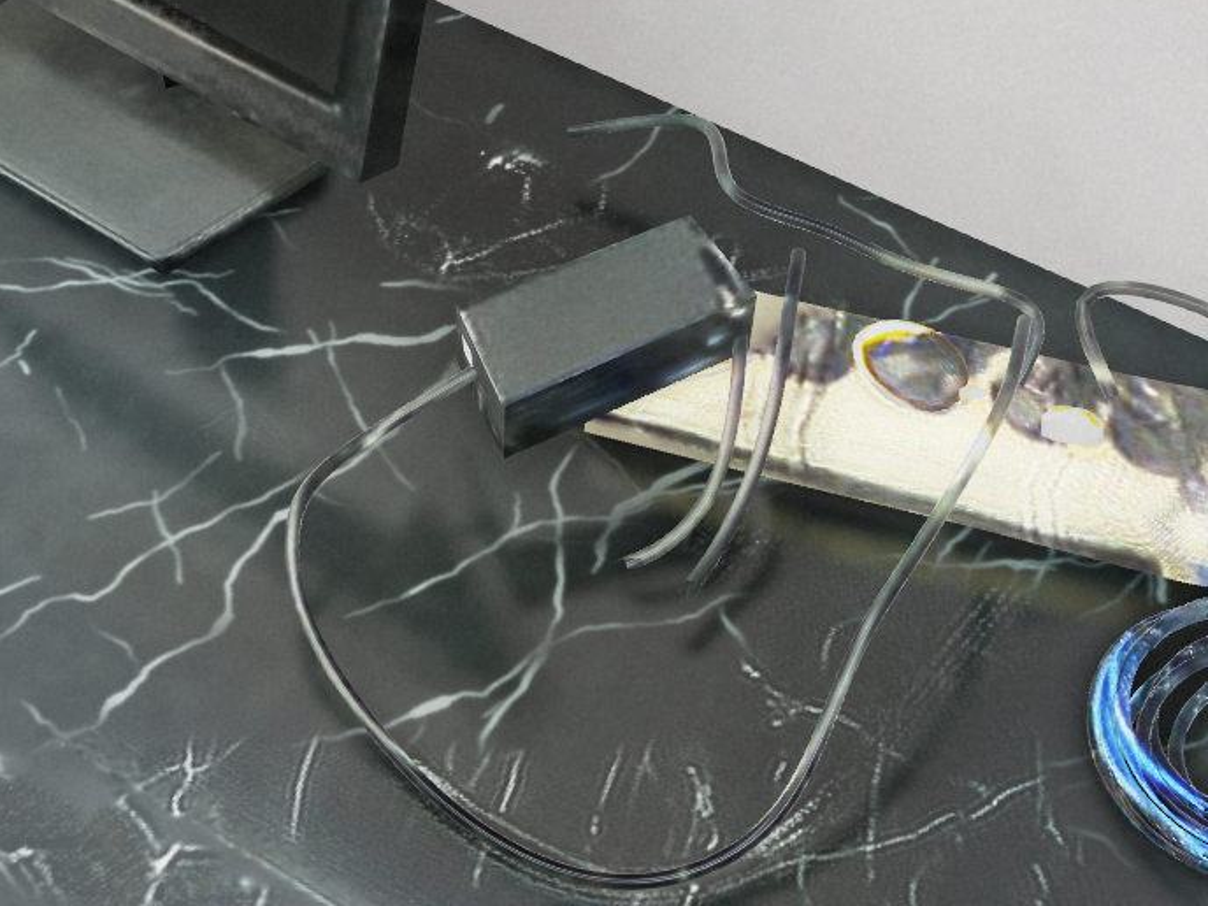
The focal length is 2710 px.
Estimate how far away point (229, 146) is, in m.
1.12
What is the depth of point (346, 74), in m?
0.96
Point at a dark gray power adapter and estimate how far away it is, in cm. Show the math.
Position in the image: (615, 337)
Opposite edges: (575, 258), (638, 400)
Size in the image = √((638 − 575)² + (400 − 258)²) = 155 px
True size ≈ 5.7 cm
Distance from the camera = focal length × true size / size in the image = 2710 × 5.7 / 155 = 99.7 cm
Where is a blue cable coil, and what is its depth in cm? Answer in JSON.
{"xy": [1112, 733], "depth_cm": 90.5}
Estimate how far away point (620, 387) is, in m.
0.98
